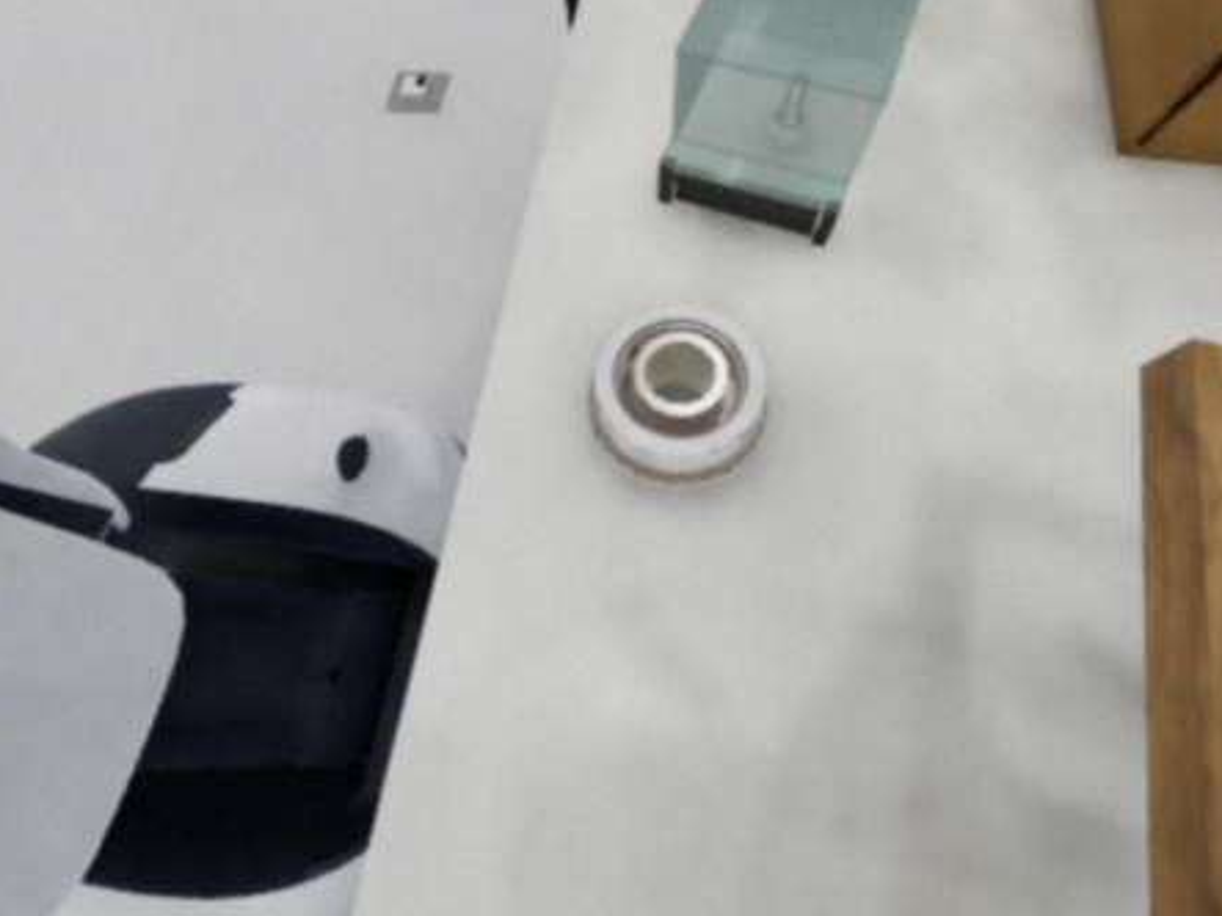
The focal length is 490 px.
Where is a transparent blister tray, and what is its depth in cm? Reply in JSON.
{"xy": [831, 20], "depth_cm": 14.8}
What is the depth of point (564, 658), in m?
0.135
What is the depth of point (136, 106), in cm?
118.1
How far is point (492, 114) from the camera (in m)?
1.129
